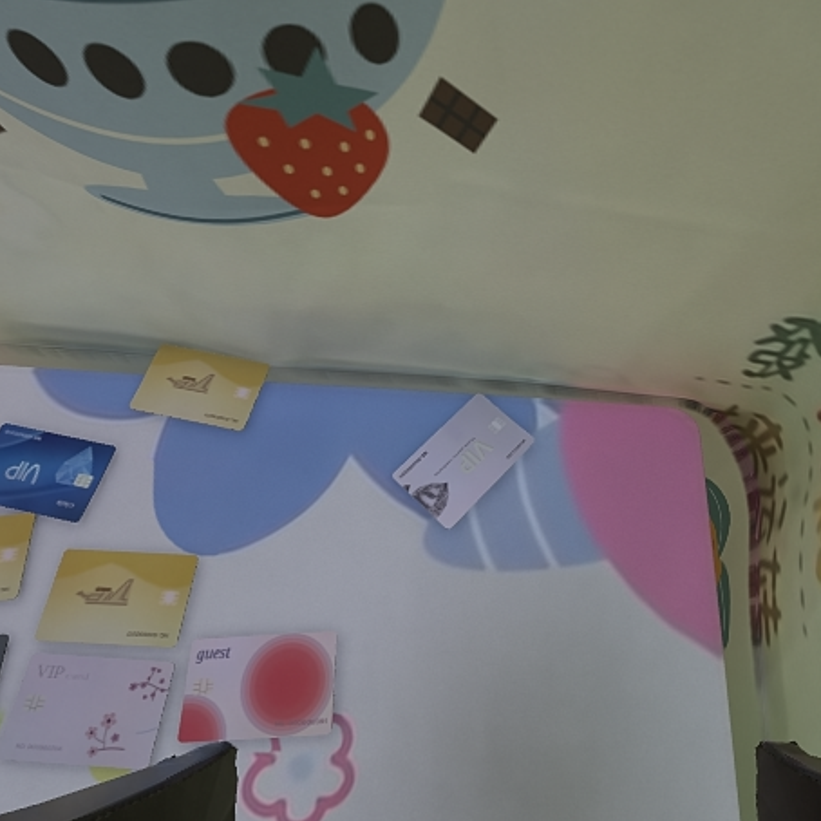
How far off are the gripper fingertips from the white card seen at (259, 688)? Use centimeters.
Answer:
That's about 31.6 centimetres.
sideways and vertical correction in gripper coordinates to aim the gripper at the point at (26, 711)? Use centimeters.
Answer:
The in-plane displacement from the gripper axis to the point at (26, 711) amounts to 26.4 centimetres to the left and 12.9 centimetres down.
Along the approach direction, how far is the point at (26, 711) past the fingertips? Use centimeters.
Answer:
Something like 25.5 centimetres.
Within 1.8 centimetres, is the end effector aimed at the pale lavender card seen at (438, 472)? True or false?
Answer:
False.
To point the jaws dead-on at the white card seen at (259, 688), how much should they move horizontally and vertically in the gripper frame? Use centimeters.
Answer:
Go 13.3 centimetres to the left and 11.8 centimetres down.
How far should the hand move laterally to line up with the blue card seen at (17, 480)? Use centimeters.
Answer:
Should be 31.5 centimetres to the left.
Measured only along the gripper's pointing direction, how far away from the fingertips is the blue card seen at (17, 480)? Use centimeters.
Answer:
31.7 centimetres in the pointing direction.
